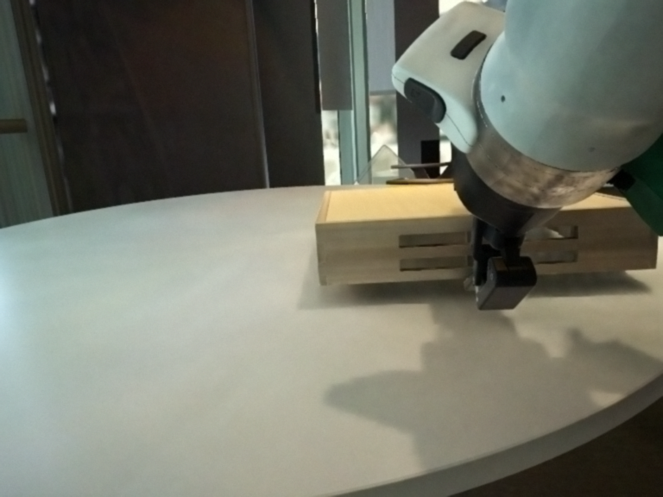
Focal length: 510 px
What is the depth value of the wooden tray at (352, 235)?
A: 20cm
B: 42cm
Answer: B
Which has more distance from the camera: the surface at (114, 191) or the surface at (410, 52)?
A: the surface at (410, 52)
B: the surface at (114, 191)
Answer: B
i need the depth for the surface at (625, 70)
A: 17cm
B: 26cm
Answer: A
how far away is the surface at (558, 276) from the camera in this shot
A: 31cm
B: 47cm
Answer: B
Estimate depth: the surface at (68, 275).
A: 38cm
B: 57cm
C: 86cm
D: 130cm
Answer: B
